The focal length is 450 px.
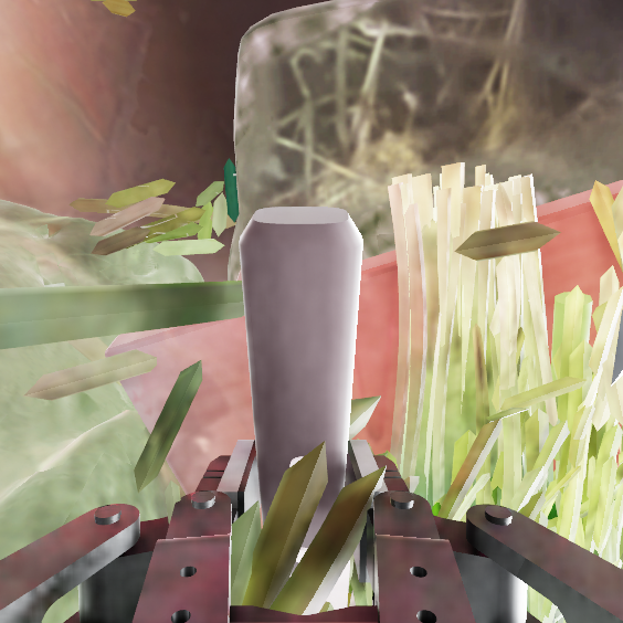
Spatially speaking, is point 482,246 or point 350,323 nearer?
point 350,323

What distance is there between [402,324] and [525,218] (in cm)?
6.5

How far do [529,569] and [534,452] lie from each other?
11.4 centimetres

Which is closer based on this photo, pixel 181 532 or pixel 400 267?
pixel 181 532

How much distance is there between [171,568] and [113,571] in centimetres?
2.7

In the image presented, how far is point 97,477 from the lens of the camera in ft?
0.68

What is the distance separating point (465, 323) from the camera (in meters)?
0.20

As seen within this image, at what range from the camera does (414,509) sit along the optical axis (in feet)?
0.31

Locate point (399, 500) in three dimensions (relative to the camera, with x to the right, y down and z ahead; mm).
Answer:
(18, 40, 95)

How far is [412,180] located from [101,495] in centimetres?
19.3

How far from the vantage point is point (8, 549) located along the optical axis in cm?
16.0

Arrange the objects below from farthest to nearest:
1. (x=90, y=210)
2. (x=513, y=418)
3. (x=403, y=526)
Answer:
(x=90, y=210)
(x=513, y=418)
(x=403, y=526)

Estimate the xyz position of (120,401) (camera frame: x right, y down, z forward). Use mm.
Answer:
(-136, 64, 318)

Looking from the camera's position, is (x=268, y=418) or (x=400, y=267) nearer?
(x=268, y=418)

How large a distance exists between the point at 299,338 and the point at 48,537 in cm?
6.2

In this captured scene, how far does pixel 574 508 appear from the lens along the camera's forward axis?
18.8 cm

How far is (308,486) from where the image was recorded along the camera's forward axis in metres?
0.10

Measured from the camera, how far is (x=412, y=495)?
0.10m

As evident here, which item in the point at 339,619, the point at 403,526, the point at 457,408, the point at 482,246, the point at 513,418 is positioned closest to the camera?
the point at 339,619

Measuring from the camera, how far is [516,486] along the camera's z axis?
0.18m

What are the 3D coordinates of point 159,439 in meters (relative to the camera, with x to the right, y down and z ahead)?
(-0.047, 0.039, 0.137)

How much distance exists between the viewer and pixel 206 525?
8.8 centimetres

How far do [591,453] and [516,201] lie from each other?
0.392 feet
